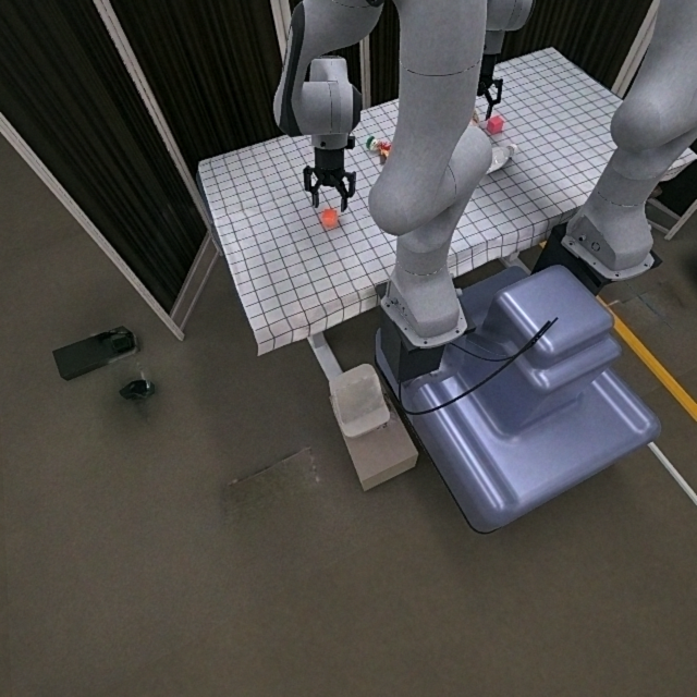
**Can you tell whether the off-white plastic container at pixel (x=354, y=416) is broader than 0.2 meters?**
No

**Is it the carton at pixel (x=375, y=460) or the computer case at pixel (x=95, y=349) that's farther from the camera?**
computer case

